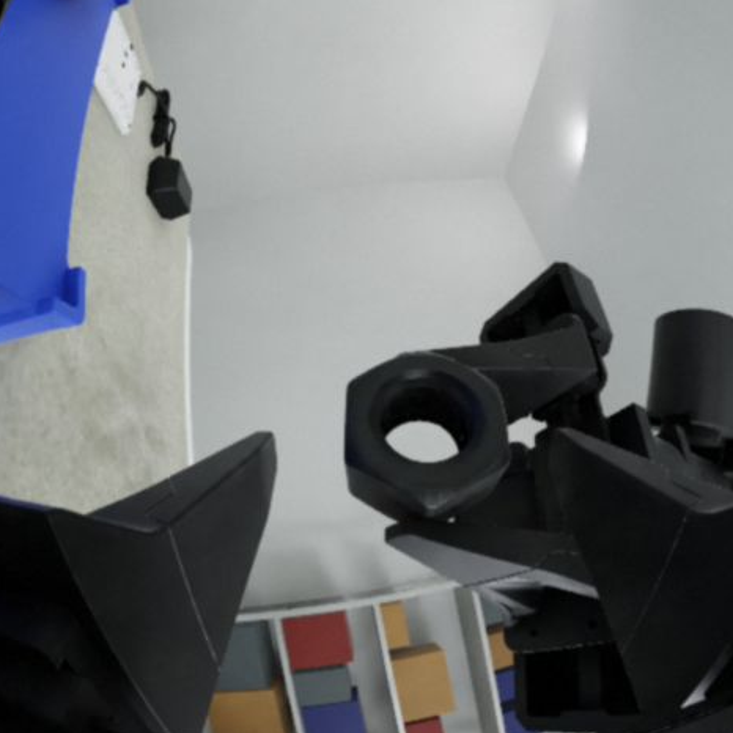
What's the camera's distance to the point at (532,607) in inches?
5.1
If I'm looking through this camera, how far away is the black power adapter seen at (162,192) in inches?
14.3
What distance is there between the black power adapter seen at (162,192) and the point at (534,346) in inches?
14.0
